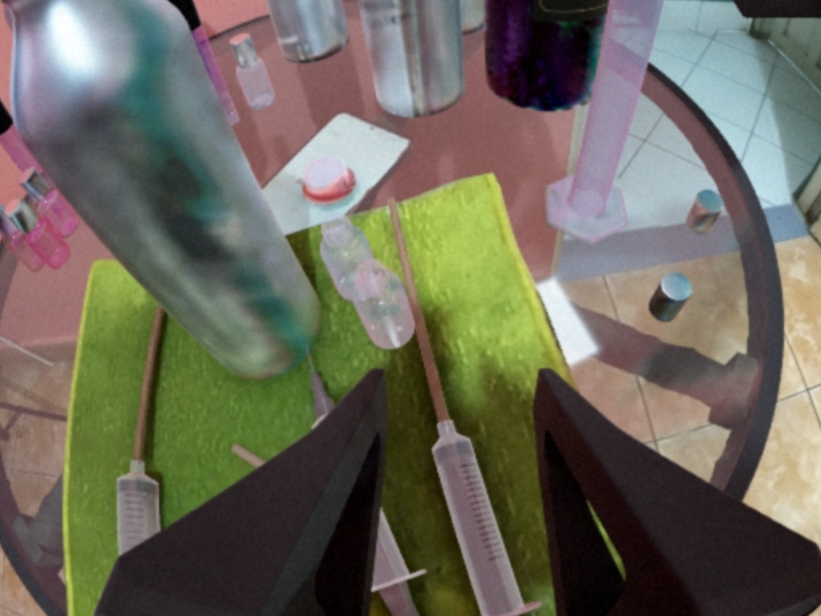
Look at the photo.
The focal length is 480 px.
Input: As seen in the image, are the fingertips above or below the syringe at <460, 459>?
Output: above
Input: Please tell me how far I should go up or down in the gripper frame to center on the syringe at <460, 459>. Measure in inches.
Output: 3.0 inches down
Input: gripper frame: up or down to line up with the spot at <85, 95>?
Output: up
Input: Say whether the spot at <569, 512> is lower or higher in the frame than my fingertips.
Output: lower
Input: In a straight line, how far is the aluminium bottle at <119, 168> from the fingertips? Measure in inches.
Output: 4.2 inches
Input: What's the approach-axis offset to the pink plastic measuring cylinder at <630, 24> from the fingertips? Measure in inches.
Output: 3.8 inches
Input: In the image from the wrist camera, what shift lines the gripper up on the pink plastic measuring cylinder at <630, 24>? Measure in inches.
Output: 2.6 inches to the right; 3.3 inches up
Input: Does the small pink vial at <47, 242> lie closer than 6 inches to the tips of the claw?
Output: no
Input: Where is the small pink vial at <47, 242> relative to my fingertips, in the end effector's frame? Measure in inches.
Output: 11.3 inches to the left; 1.2 inches down; 5.7 inches forward
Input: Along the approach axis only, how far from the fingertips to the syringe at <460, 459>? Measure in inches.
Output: 1.5 inches
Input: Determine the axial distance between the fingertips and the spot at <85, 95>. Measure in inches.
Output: 0.5 inches
